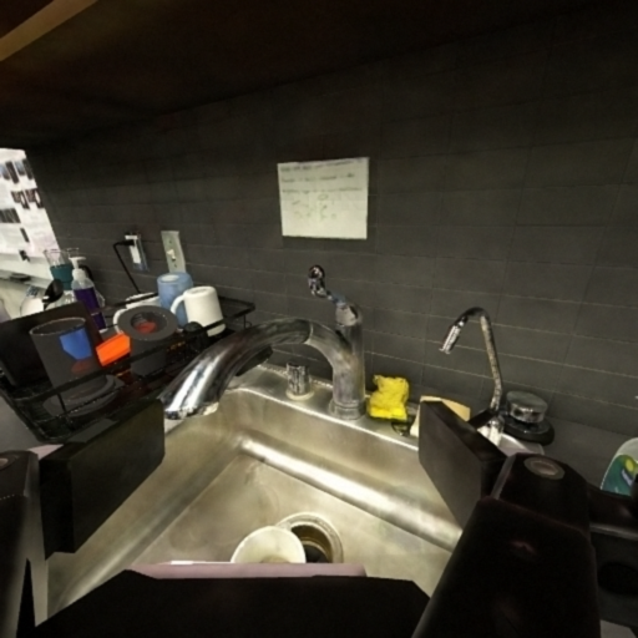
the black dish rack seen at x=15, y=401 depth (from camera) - 34.8cm
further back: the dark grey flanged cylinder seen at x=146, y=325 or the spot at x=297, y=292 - the spot at x=297, y=292
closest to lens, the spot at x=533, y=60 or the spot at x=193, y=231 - the spot at x=533, y=60
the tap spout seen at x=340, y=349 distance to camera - 42.2cm
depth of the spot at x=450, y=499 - 7.6cm
